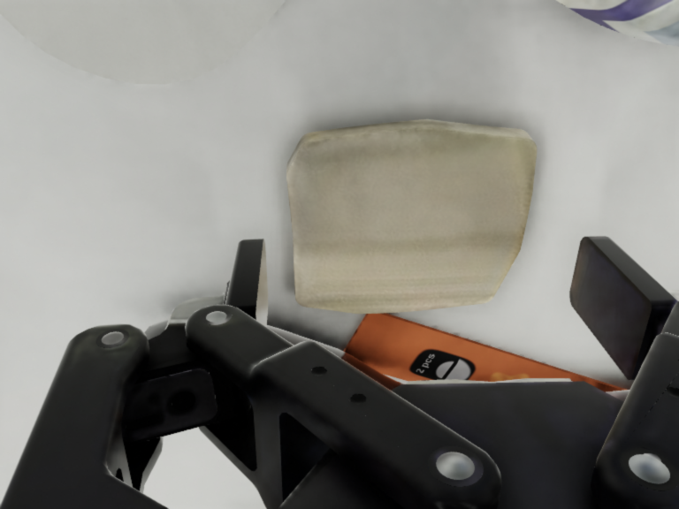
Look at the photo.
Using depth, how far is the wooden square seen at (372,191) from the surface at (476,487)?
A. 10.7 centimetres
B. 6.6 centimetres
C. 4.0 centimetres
A. 10.7 centimetres

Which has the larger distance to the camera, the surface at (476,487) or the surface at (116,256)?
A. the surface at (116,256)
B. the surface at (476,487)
A. the surface at (116,256)

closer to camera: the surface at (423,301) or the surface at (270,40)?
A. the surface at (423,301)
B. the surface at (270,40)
B. the surface at (270,40)

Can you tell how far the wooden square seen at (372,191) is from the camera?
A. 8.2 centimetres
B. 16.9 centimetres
B. 16.9 centimetres

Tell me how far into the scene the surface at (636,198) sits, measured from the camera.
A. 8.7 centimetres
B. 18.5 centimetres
B. 18.5 centimetres

